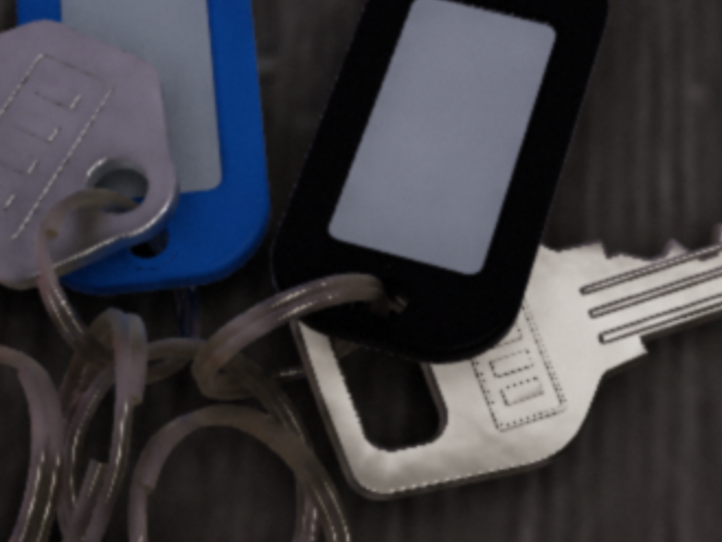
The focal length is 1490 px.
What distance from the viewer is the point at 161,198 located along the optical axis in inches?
5.10

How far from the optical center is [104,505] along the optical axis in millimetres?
105

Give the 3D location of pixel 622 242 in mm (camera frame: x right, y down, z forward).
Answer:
(24, -3, 139)

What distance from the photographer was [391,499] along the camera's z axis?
13.0cm

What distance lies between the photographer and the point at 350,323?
0.124 metres

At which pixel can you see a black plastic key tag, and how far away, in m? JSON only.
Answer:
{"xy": [481, 77], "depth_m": 0.138}

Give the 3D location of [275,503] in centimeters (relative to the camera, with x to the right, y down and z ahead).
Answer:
(-0.8, 2.0, 12.9)

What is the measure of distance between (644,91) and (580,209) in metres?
0.014

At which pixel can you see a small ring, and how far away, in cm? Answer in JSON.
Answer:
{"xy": [262, 312], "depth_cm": 11.6}

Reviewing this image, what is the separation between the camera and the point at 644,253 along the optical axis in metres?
0.139

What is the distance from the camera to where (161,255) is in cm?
13.0

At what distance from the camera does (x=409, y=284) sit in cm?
12.6

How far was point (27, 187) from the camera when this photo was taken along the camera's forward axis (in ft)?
0.428
